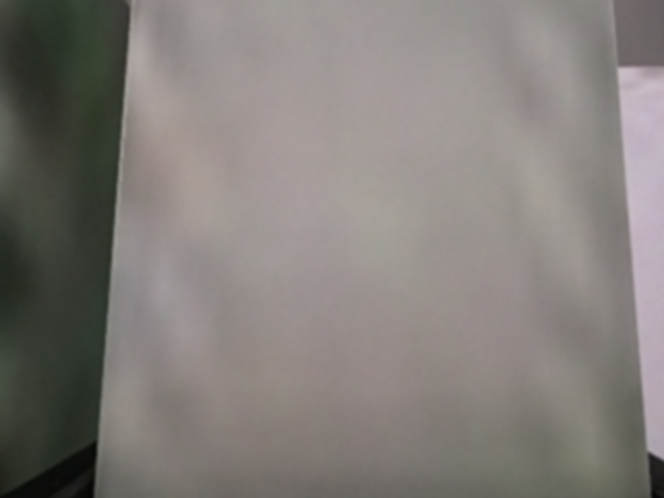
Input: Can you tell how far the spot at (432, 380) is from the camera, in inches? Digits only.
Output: 2.4
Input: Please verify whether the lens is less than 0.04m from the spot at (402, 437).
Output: No.
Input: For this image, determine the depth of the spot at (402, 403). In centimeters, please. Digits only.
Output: 6.0
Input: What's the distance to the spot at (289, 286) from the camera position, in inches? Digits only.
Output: 2.5
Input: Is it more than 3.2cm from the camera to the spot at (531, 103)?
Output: Yes.
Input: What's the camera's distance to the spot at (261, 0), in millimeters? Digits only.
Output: 70
